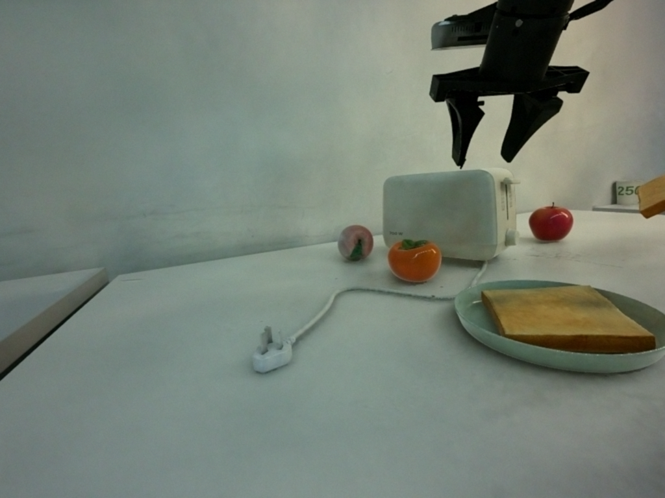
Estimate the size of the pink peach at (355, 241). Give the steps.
Actual span ≈ 7.6 cm
Edges: (355, 224), (355, 261)
Span in pixels = 261 − 224 = 37 px
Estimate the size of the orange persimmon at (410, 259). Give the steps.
Actual span ≈ 8.1 cm
Edges: (387, 259), (440, 261)
Span in pixels = √((440 − 387)² + (261 − 259)²) = 53 px
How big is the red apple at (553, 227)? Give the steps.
Actual span ≈ 7.9 cm
Edges: (545, 206), (558, 240)
Span in pixels = √((558 − 545)² + (240 − 206)²) = 36 px
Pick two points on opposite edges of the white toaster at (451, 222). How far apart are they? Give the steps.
Actual span ≈ 15.2 cm
Edges: (451, 171), (451, 257)
Span in pixels = 257 − 171 = 86 px
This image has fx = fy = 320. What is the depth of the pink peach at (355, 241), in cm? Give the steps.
Depth = focal length × actual span / span in pixels = 320 × 7.6 / 37 = 65.7 cm
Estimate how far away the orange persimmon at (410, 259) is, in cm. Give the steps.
Depth = focal length × actual span / span in pixels = 320 × 8.1 / 53 = 48.9 cm
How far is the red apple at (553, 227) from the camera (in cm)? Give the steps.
Depth = focal length × actual span / span in pixels = 320 × 7.9 / 36 = 70.2 cm
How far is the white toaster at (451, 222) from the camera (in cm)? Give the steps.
Depth = focal length × actual span / span in pixels = 320 × 15.2 / 86 = 56.6 cm
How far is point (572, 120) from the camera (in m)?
1.146
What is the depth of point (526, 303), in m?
0.348
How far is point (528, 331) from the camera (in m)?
0.294
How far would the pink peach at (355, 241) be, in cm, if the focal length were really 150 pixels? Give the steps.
Depth = focal length × actual span / span in pixels = 150 × 7.6 / 37 = 30.8 cm
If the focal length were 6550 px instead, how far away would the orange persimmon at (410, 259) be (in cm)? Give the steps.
Depth = focal length × actual span / span in pixels = 6550 × 8.1 / 53 = 1001.0 cm
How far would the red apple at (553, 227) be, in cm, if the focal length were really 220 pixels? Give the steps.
Depth = focal length × actual span / span in pixels = 220 × 7.9 / 36 = 48.3 cm
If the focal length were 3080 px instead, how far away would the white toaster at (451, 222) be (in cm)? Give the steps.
Depth = focal length × actual span / span in pixels = 3080 × 15.2 / 86 = 544.4 cm
